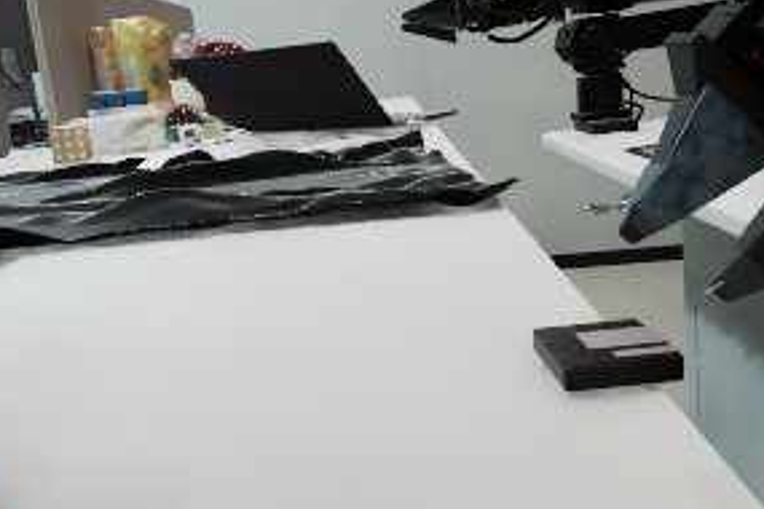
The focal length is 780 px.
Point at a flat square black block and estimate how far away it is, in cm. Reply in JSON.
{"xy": [566, 360], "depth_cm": 24.7}
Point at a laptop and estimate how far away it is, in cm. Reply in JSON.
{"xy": [285, 89], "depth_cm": 131.8}
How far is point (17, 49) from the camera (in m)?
1.835
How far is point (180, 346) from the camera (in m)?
0.324
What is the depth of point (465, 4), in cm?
94.5
